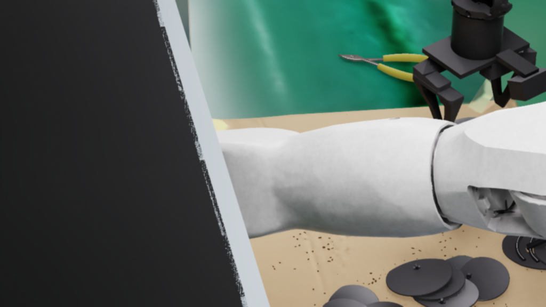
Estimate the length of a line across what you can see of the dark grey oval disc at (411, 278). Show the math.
Physical size ≈ 7.1 cm
Endpoints: (386, 284), (452, 271)
Apparent size = √((452 − 386)² + (284 − 271)²) = 67 px
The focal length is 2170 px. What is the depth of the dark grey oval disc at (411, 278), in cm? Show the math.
Distance from the camera = focal length × physical size / apparent size = 2170 × 7.1 / 67 = 230.0 cm
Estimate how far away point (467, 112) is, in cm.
256.0
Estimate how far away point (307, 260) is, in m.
2.343
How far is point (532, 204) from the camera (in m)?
1.803
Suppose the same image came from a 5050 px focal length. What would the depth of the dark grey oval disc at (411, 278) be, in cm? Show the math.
Distance from the camera = focal length × physical size / apparent size = 5050 × 7.1 / 67 = 535.1 cm
